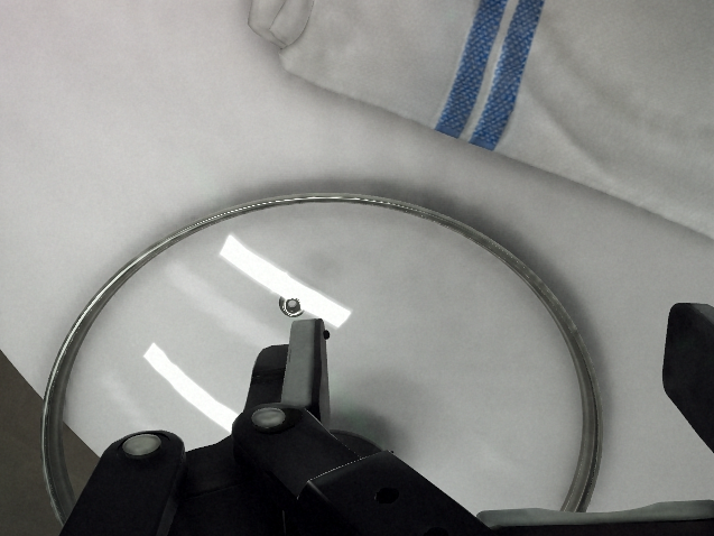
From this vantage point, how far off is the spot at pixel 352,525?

approximately 8.5 cm

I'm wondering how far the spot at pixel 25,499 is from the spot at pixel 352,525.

approximately 124.0 cm

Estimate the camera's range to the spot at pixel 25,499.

approximately 116.7 cm

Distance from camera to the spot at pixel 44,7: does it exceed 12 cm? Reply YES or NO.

YES

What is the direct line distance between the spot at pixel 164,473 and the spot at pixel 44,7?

approximately 22.7 cm

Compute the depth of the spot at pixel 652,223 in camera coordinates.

approximately 31.5 cm

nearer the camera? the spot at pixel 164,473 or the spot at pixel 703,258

the spot at pixel 164,473

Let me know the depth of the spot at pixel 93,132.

approximately 29.0 cm

